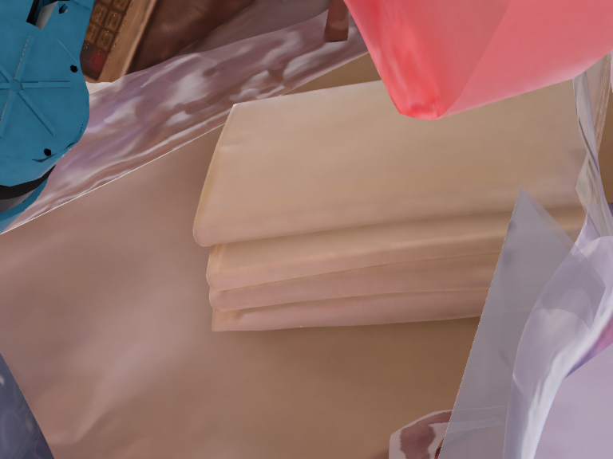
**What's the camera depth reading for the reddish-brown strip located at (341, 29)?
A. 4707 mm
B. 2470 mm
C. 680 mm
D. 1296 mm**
D.

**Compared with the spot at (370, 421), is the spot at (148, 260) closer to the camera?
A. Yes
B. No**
B.

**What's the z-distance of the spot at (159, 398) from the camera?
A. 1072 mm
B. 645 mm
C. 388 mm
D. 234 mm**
A.

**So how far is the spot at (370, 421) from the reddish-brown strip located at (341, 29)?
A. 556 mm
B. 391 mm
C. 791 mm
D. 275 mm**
B.

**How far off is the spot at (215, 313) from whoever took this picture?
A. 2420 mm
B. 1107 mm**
B.

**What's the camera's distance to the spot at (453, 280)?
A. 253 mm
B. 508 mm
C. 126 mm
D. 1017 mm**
D.

